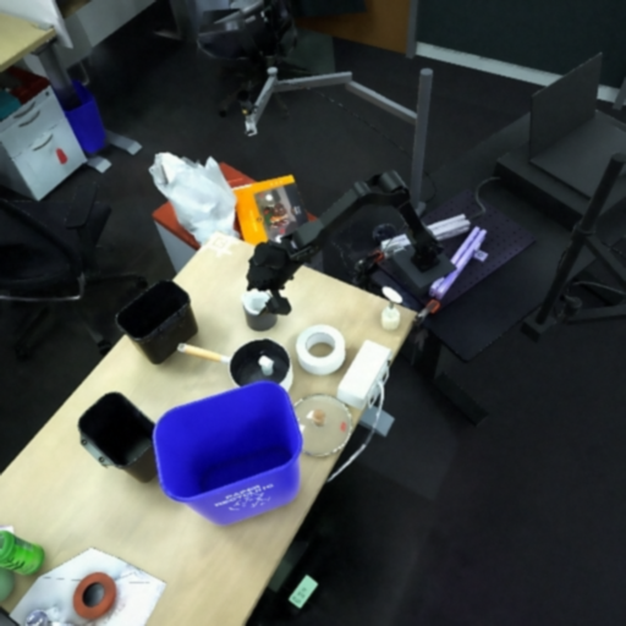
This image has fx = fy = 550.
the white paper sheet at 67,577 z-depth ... 4.1 ft
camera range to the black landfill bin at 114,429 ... 4.7 ft
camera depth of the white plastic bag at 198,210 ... 6.3 ft
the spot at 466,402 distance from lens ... 7.0 ft
